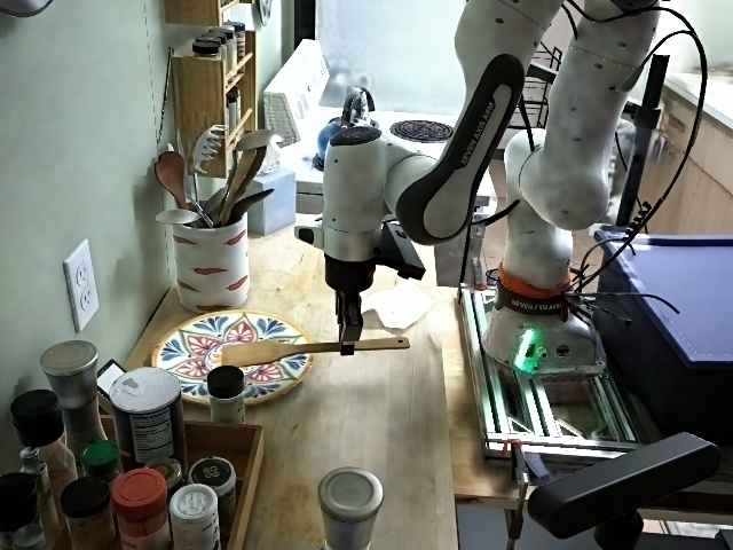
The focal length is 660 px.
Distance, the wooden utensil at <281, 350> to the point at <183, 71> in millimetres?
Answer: 562 mm.
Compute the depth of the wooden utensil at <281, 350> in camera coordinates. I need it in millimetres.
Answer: 1040 mm.
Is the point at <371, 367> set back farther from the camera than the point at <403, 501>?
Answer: Yep.
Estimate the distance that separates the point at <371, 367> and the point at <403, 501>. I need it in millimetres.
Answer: 290 mm.
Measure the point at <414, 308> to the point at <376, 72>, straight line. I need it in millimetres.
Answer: 1479 mm.
